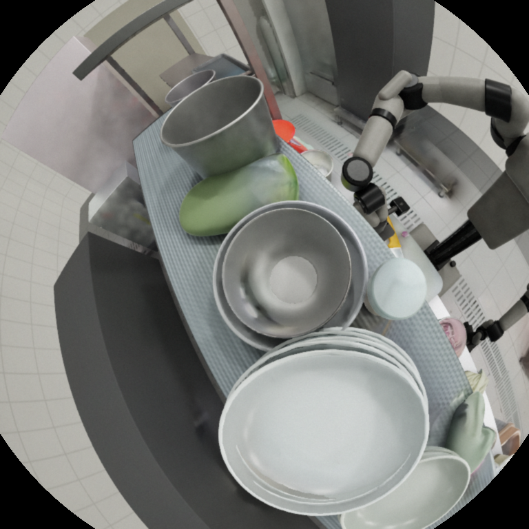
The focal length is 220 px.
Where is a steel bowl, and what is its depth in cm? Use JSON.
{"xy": [282, 262], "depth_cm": 26.5}
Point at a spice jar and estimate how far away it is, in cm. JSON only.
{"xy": [386, 288], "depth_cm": 15.9}
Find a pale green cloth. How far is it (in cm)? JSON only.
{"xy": [460, 409], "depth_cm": 14.2}
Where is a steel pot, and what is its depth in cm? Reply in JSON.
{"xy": [212, 123], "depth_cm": 33.5}
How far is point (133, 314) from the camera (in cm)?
127.7
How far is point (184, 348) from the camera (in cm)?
154.1
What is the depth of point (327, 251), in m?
0.236
